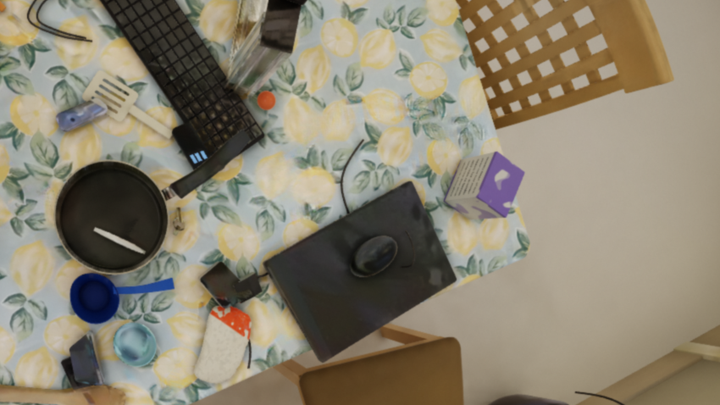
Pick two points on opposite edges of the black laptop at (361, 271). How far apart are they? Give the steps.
Physical size ≈ 33.5 cm
Endpoints: (290, 313), (434, 230)
Size in the image = √((434 − 290)² + (313 − 230)²) = 166 px
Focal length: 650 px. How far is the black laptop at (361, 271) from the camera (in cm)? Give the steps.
Depth = focal length × physical size / size in the image = 650 × 33.5 / 166 = 131.2 cm
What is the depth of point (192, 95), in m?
1.15
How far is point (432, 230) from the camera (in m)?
1.29
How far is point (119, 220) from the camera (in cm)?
113.9
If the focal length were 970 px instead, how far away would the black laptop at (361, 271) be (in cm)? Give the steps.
Depth = focal length × physical size / size in the image = 970 × 33.5 / 166 = 195.8 cm
